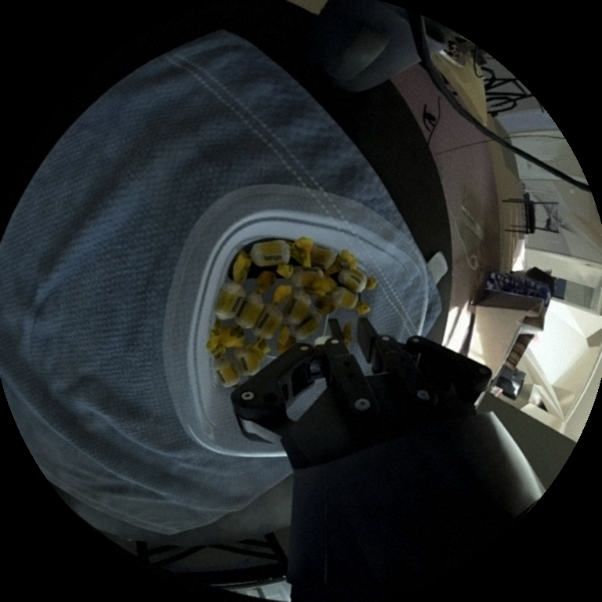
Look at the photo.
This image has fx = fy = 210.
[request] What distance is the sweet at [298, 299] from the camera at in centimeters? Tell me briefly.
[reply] Depth: 14.5 cm.
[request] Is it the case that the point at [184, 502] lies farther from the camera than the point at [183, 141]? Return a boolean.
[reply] True
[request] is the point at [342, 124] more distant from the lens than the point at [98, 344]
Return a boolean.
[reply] True
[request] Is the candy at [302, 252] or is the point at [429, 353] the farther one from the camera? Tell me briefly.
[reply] It's the candy at [302, 252].
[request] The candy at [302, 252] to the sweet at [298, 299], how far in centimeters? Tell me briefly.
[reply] My estimate is 3.2 cm.
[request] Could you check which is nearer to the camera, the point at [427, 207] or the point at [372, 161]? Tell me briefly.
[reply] Going with the point at [372, 161].
